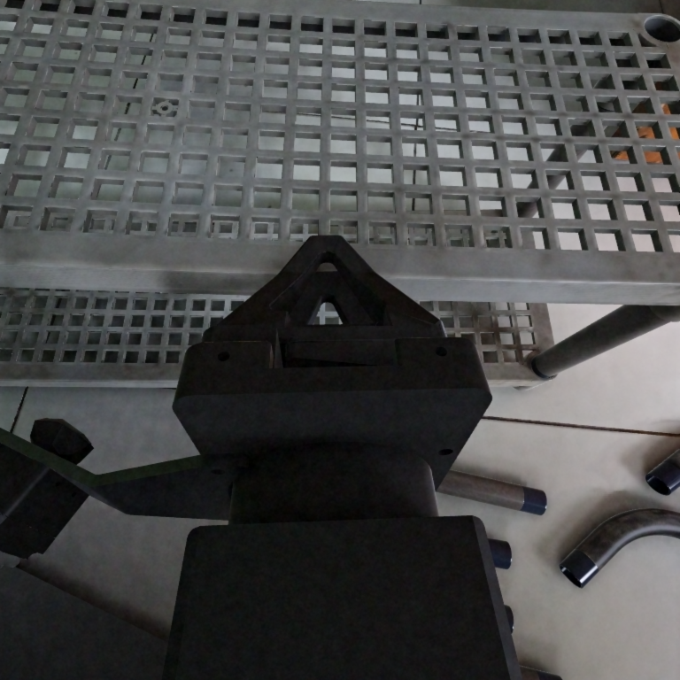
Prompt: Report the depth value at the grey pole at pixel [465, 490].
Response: Approximately 38.4 centimeters

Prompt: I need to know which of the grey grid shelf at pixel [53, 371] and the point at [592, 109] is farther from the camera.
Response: The grey grid shelf at pixel [53, 371]

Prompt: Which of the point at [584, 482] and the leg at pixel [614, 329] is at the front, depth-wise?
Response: The leg at pixel [614, 329]

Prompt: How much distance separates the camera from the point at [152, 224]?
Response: Approximately 49.6 centimeters

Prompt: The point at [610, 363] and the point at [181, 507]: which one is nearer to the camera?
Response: The point at [181, 507]

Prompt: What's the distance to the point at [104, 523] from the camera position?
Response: Approximately 38.5 centimeters

